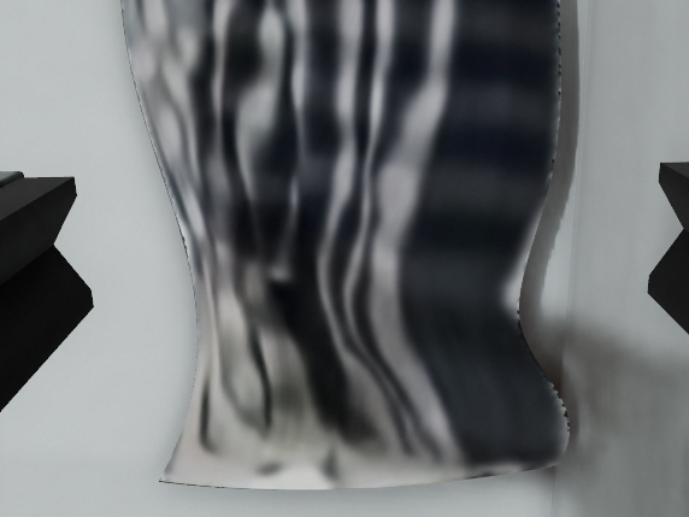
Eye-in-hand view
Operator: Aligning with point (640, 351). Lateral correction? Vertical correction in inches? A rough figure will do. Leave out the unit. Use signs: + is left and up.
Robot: -2, -1
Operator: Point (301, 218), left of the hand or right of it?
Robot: left
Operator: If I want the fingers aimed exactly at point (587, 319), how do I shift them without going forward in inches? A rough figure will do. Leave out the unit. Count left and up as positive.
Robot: -2, -1
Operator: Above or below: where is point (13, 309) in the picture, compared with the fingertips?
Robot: below
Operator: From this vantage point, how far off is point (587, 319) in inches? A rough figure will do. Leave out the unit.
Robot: 7
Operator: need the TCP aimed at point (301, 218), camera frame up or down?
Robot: down
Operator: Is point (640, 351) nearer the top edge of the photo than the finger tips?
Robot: no
